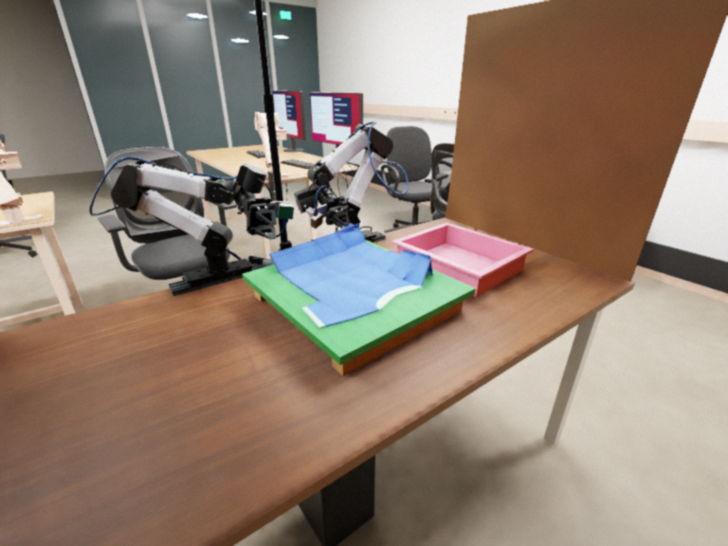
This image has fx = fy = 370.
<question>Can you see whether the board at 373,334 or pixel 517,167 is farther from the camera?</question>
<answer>pixel 517,167</answer>
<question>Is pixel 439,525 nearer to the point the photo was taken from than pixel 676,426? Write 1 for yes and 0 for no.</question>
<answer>1</answer>
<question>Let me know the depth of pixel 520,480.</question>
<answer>4 feet</answer>
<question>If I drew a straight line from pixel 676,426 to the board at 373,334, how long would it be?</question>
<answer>5 feet</answer>
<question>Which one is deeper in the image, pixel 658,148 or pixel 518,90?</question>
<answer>pixel 518,90</answer>
